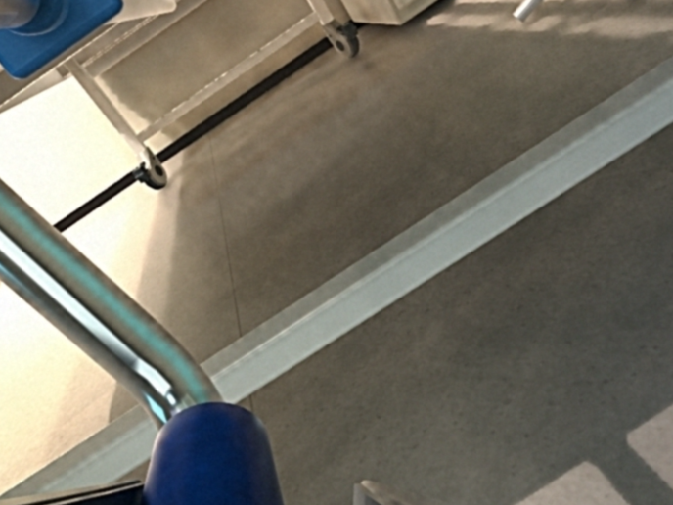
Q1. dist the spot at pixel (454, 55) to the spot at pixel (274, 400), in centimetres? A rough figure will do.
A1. About 94 centimetres.

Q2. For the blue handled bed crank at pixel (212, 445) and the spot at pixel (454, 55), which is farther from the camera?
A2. The more distant is the spot at pixel (454, 55).

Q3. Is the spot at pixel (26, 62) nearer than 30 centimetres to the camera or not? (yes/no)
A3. Yes.

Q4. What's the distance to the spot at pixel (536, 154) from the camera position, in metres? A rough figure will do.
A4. Roughly 0.40 metres from the viewpoint.

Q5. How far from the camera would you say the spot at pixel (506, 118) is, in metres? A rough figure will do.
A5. Approximately 0.90 metres.

